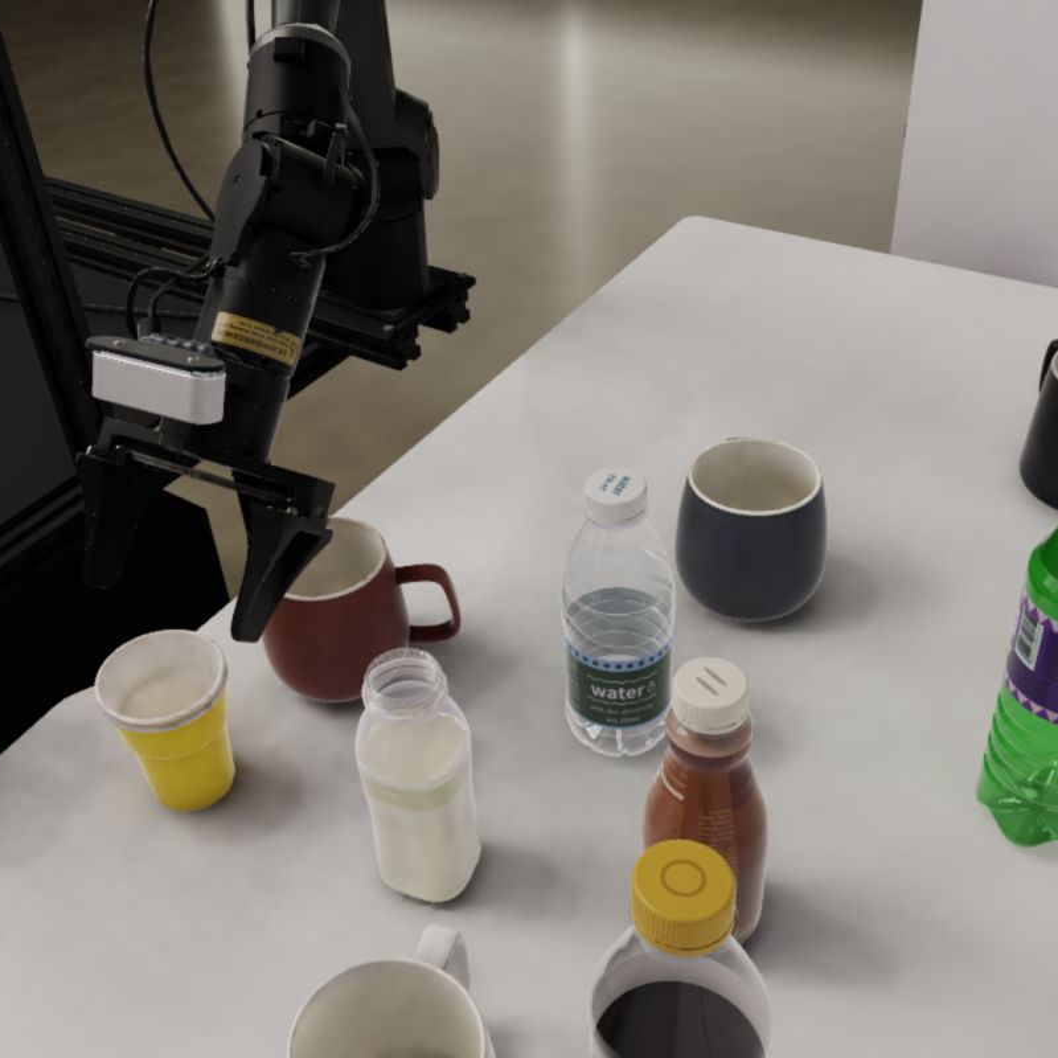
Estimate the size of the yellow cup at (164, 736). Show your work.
Physical size: about 10.2 cm
Opposite edges: (157, 631), (169, 807)
Apparent size = sqrt((169 - 157)^2 + (807 - 631)^2) = 176 px
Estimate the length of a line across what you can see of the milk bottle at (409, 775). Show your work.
Physical size: about 5.6 cm
Opposite edges: (361, 780), (471, 770)
Apparent size = sqrt((471 - 361)^2 + (780 - 770)^2) = 110 px
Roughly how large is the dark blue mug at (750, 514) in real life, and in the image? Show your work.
Physical size: about 11.6 cm
Opposite edges: (750, 438), (750, 621)
Apparent size = 621 - 438 = 183 px
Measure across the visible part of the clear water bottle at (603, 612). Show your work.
Physical size: about 5.9 cm
Opposite edges: (560, 612), (674, 612)
Apparent size = 674 - 560 = 114 px
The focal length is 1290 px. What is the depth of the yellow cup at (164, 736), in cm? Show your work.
Depth = focal length * physical size / apparent size = 1290 * 10.2 / 176 = 74.8 cm
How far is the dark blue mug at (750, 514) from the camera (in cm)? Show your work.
Depth = focal length * physical size / apparent size = 1290 * 11.6 / 183 = 81.8 cm
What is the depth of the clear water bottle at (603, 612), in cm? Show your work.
Depth = focal length * physical size / apparent size = 1290 * 5.9 / 114 = 66.8 cm
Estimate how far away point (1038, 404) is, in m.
0.849
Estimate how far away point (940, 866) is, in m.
0.655
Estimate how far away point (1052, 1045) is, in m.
0.577
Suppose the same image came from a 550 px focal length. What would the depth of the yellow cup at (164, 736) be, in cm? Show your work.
Depth = focal length * physical size / apparent size = 550 * 10.2 / 176 = 31.9 cm
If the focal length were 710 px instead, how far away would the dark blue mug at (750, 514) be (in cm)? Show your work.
Depth = focal length * physical size / apparent size = 710 * 11.6 / 183 = 45.0 cm
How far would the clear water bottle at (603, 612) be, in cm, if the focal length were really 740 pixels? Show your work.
Depth = focal length * physical size / apparent size = 740 * 5.9 / 114 = 38.3 cm
